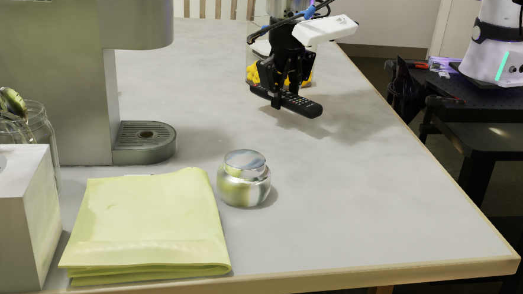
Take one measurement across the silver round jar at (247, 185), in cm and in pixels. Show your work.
Real size ≈ 8.1 cm
Endpoints: (216, 184), (270, 186)
Size in pixels = √((270 - 216)² + (186 - 184)²) = 54 px
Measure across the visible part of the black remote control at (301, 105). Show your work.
Real size ≈ 8.5 cm
Endpoints: (281, 97), (321, 114)
Size in pixels = √((321 - 281)² + (114 - 97)²) = 43 px
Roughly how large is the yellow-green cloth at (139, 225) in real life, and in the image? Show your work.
Real size ≈ 17.8 cm
Endpoints: (72, 231), (219, 219)
Size in pixels = √((219 - 72)² + (231 - 219)²) = 147 px
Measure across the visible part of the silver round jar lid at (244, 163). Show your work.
Real size ≈ 6.1 cm
Endpoints: (223, 163), (265, 163)
Size in pixels = 265 - 223 = 42 px
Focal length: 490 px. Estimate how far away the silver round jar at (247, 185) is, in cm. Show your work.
Distance = focal length · real size / size in pixels = 490 · 8.1 / 54 = 73.5 cm
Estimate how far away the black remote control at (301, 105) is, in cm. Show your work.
Distance = focal length · real size / size in pixels = 490 · 8.5 / 43 = 96.9 cm
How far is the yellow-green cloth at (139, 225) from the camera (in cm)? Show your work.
Distance = focal length · real size / size in pixels = 490 · 17.8 / 147 = 59.3 cm
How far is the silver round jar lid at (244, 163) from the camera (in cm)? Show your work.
Distance = focal length · real size / size in pixels = 490 · 6.1 / 42 = 71.2 cm
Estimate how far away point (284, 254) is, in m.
0.638
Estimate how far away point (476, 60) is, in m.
1.237
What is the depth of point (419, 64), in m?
1.365
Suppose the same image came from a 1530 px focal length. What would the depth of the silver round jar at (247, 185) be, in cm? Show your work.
Distance = focal length · real size / size in pixels = 1530 · 8.1 / 54 = 229.5 cm
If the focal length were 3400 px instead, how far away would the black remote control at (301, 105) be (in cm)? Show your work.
Distance = focal length · real size / size in pixels = 3400 · 8.5 / 43 = 672.1 cm
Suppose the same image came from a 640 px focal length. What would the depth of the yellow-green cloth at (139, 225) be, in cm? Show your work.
Distance = focal length · real size / size in pixels = 640 · 17.8 / 147 = 77.5 cm
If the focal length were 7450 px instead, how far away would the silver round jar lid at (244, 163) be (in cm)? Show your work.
Distance = focal length · real size / size in pixels = 7450 · 6.1 / 42 = 1082.0 cm
